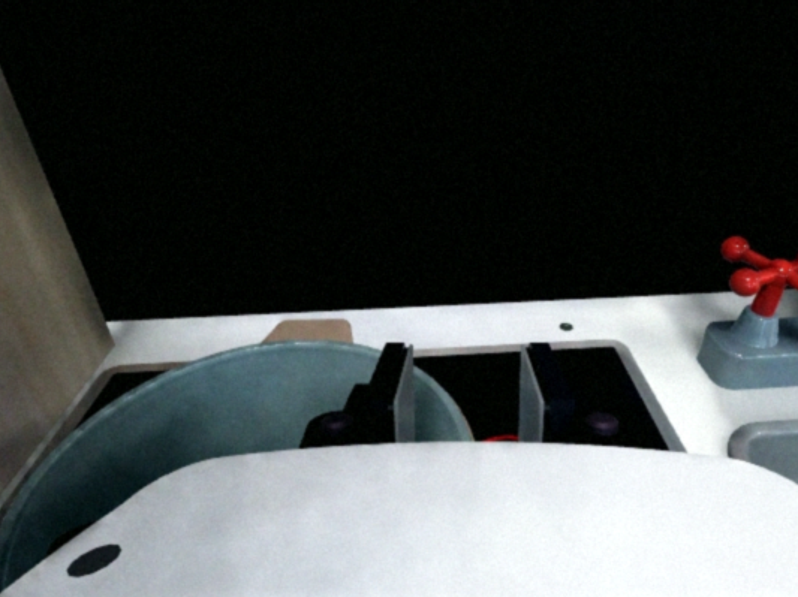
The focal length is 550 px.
In the end effector frame, what up/down move lines me up with the red tap handle at (765,291), in centimeters? Reply in plain English.
Viewed through the wrist-mounted camera, the red tap handle at (765,291) is displaced vertically from the gripper's boresight by 0.5 centimeters up.
Can you tell me the distance from the gripper's fingers to the surface at (0,361), in centimeters? Reply in plain English.
The distance from the fingertips to the surface at (0,361) is 19.9 centimeters.
lateral delta fingertips to the red tap handle at (765,291)
(Unit: centimeters) Reply in plain English.
The off-center distance of the red tap handle at (765,291) from the gripper centerline is 14.2 centimeters to the right.
